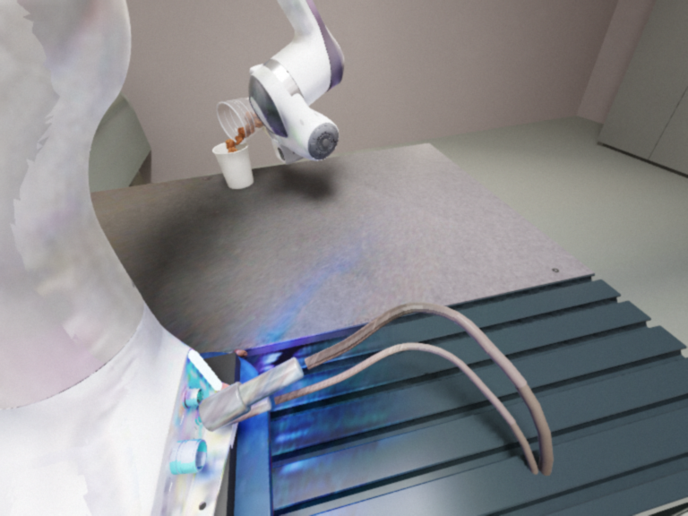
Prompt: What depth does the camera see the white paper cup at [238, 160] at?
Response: 747 millimetres

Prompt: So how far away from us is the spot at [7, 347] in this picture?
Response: 170 millimetres

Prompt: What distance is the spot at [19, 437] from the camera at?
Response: 204 millimetres

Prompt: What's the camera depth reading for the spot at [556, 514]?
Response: 271 millimetres

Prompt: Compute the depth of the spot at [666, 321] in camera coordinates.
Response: 1335 millimetres

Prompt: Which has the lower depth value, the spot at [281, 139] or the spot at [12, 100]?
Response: the spot at [12, 100]

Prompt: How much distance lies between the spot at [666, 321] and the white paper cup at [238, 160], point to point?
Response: 1754 millimetres

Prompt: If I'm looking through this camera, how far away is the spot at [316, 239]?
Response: 601 millimetres

